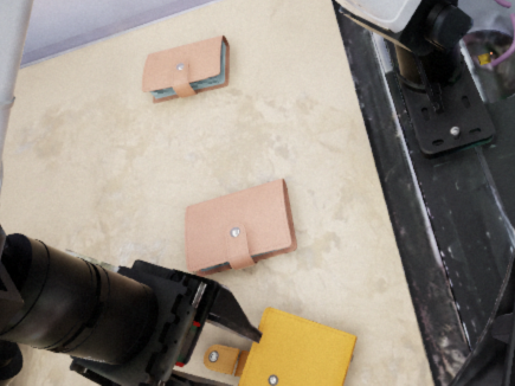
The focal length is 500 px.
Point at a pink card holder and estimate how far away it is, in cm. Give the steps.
Pixel: (246, 218)
Edges: (184, 246), (292, 214)
Size in pixels = √((292 − 184)² + (246 − 214)²) = 113 px
Real size ≈ 11.1 cm
Distance = focal length × real size / size in pixels = 500 × 11.1 / 113 = 49.1 cm
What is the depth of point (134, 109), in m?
0.645
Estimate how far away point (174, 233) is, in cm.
53.5
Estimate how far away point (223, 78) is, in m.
0.620
